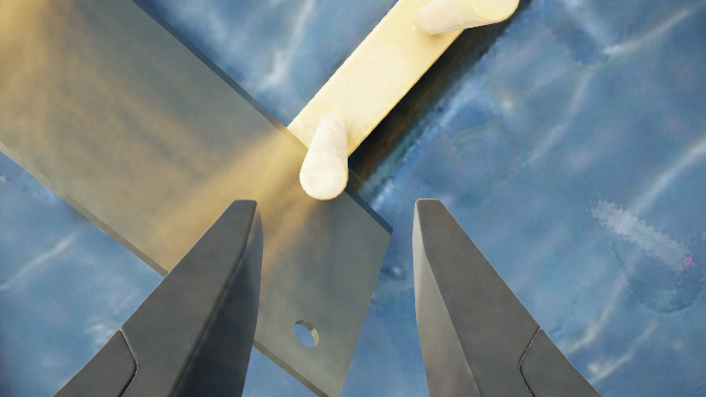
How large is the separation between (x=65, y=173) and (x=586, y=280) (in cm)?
18.0

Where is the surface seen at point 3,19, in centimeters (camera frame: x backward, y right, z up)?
(-15.0, -8.1, 4.1)

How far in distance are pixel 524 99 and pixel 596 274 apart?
0.069 meters

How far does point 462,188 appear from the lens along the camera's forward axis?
0.227 metres

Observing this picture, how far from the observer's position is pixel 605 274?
0.235 m

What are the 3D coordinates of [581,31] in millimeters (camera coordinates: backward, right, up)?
(-215, 76, 56)

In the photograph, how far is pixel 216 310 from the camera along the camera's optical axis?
0.280ft

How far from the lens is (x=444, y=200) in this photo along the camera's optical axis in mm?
227

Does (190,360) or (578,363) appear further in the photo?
(578,363)

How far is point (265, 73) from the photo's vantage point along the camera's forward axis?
0.711 feet

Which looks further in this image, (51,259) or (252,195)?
(51,259)

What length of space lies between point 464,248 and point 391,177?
0.427 ft

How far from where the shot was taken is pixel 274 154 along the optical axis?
19.0 centimetres

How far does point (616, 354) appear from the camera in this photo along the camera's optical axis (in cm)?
24.2

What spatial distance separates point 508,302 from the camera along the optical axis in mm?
85

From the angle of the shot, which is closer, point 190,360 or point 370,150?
point 190,360

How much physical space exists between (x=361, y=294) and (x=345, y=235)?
0.020 m
